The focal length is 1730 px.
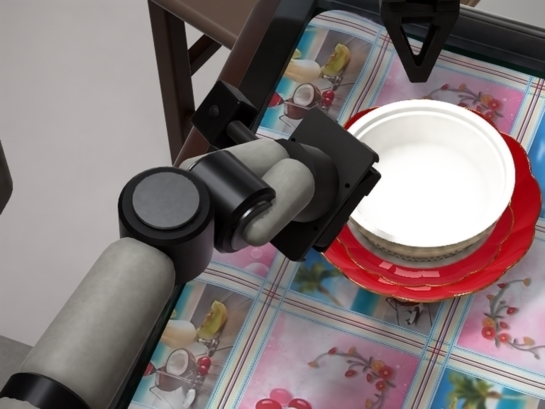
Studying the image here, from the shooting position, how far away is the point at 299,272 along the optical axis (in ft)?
4.978

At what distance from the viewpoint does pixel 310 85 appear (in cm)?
161.3

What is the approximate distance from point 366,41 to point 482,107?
5.10 inches

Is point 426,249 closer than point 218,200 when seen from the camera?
No

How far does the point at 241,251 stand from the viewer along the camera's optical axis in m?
1.523

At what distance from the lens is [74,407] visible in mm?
1064

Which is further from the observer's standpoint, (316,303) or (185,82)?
(185,82)

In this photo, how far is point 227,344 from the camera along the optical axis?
147.6 centimetres

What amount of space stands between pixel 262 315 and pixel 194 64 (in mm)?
825

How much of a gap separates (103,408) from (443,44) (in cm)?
55.7

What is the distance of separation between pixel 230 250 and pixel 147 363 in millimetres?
297

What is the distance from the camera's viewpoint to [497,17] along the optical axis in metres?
1.666

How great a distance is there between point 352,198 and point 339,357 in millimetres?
219

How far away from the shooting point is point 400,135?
1515mm

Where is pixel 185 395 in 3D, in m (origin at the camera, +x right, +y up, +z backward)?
(-0.073, -0.160, -1.452)

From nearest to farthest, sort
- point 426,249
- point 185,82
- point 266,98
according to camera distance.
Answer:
1. point 426,249
2. point 266,98
3. point 185,82

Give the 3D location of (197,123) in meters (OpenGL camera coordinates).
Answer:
(-0.058, 0.062, -1.332)

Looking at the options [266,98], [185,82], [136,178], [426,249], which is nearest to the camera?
[136,178]

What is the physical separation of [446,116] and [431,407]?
9.93 inches

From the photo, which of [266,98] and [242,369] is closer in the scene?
[242,369]

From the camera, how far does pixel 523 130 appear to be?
1590 millimetres

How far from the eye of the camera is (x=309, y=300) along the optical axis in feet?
4.929

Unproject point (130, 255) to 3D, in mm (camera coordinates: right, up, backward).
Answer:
(-92, -33, -1125)
